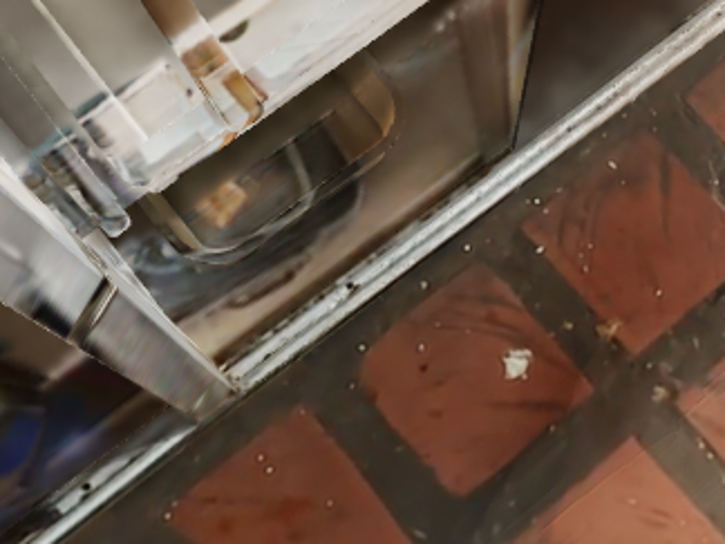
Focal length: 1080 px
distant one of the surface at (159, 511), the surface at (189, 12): surface at (159, 511)
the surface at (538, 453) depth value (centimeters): 116.4
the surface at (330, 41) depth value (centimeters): 72.8
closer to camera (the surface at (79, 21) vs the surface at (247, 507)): surface at (79, 21)
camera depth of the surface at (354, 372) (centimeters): 120.1
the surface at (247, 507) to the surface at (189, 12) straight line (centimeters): 61.6
